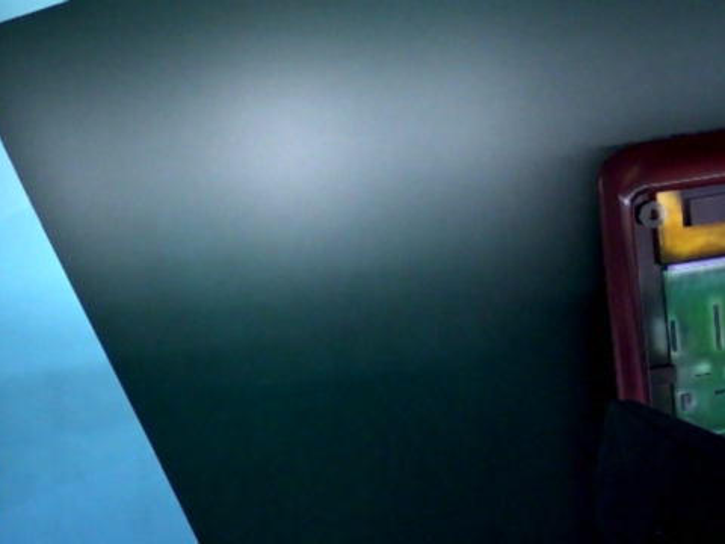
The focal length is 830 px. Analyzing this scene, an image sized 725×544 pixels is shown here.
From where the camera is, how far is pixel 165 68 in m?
0.144

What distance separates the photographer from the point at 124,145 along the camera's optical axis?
14.5 centimetres

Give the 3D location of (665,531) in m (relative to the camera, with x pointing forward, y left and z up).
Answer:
(0.077, -0.028, -0.024)

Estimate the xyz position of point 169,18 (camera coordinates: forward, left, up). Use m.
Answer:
(0.142, 0.033, 0.044)

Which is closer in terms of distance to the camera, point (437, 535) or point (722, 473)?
point (722, 473)

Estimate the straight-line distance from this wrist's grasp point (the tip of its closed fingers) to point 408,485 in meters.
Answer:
0.070

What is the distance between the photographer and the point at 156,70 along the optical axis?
14.4 cm

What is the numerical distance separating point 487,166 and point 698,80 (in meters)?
0.040

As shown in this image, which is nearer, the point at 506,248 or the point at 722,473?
the point at 722,473

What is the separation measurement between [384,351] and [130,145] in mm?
59

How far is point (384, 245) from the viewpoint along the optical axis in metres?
0.151

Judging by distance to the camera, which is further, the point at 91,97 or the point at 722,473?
the point at 91,97

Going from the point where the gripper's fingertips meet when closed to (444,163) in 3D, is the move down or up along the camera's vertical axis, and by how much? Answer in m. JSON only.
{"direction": "up", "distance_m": 0.039}

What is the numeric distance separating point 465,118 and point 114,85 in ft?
0.204

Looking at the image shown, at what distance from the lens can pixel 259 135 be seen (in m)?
0.146

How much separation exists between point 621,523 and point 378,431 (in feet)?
0.238

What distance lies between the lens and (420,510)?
0.159 m

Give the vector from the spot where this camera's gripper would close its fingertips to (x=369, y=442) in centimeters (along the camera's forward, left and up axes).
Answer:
(6.3, -0.9, -1.2)

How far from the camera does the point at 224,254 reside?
0.490 ft

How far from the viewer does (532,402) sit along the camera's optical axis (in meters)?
0.157

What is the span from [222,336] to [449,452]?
0.157 feet

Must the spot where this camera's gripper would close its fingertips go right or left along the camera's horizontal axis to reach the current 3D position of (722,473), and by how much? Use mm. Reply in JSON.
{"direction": "right", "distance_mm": 36}

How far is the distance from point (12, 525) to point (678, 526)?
0.411ft

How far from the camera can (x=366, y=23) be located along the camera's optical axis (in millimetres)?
144

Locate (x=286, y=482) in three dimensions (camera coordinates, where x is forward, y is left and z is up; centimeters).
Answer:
(15.7, 1.4, -4.0)
